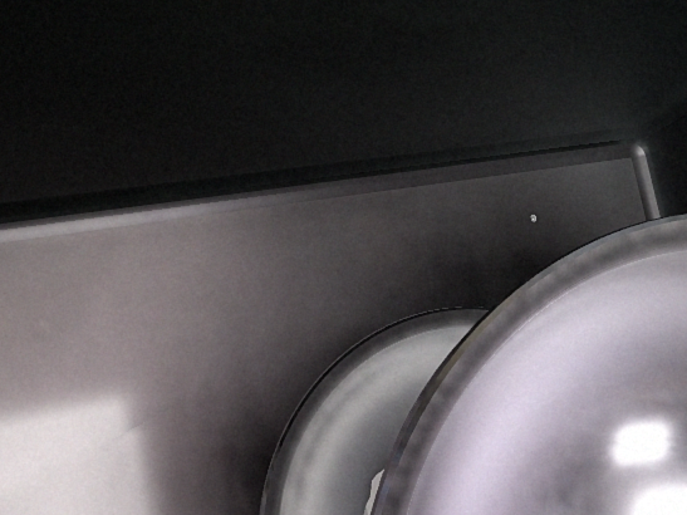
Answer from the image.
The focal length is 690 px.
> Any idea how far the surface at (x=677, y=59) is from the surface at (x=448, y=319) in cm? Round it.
11
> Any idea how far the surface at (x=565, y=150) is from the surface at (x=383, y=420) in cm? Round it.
13
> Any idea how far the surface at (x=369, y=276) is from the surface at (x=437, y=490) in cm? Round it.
13
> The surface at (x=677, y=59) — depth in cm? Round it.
21
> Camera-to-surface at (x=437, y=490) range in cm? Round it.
12
